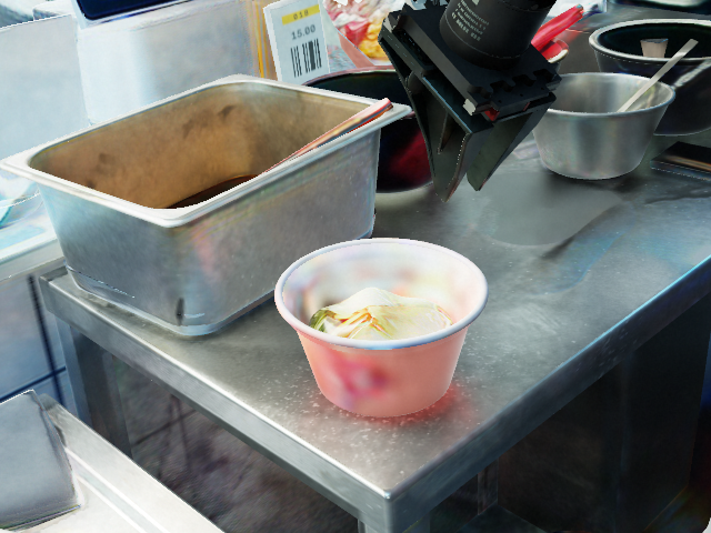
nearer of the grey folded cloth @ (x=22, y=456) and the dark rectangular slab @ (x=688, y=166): the grey folded cloth
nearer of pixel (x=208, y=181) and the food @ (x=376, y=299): the food @ (x=376, y=299)
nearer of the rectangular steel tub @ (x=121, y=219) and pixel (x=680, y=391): the rectangular steel tub @ (x=121, y=219)
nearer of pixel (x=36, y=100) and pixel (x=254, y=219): pixel (x=254, y=219)
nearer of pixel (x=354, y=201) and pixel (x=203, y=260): pixel (x=203, y=260)
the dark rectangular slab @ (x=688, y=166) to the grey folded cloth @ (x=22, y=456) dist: 79cm
